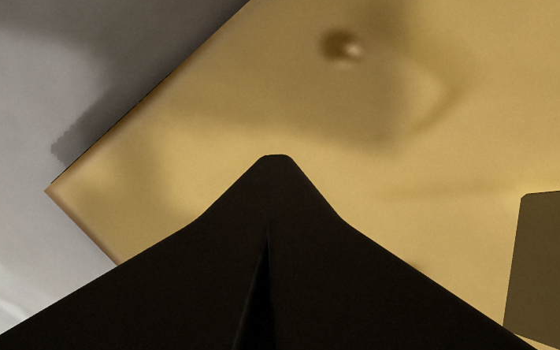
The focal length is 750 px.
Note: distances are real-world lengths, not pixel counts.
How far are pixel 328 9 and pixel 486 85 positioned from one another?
3.4cm

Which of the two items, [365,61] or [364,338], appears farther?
[365,61]

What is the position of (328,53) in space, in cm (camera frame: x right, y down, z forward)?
(1.0, -2.5, 15.5)

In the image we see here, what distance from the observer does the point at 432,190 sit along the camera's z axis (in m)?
0.163

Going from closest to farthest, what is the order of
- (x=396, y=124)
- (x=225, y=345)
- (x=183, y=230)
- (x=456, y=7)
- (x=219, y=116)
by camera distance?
1. (x=225, y=345)
2. (x=183, y=230)
3. (x=456, y=7)
4. (x=396, y=124)
5. (x=219, y=116)

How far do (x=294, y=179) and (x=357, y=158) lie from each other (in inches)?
3.16

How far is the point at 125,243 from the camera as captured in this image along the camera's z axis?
22.2 centimetres

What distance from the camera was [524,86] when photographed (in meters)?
0.140

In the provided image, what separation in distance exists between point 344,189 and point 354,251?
0.367ft

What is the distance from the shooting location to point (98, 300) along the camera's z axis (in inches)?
2.08

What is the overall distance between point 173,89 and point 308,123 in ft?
0.115

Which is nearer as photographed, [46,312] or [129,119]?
[46,312]

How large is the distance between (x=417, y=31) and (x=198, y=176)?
7.4 centimetres

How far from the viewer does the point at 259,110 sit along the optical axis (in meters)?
0.172

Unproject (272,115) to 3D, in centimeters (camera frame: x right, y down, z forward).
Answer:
(-0.2, -1.4, 17.1)

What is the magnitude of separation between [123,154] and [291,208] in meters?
0.132

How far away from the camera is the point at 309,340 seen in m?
0.046

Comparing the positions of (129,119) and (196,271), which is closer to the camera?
(196,271)

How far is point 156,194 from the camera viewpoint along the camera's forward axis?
0.204m

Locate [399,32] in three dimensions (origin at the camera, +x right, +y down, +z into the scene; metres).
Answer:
(0.023, -0.028, 0.145)

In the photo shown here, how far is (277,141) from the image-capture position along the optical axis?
0.174 metres

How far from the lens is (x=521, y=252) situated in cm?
16.2

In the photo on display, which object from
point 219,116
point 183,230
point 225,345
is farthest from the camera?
point 219,116
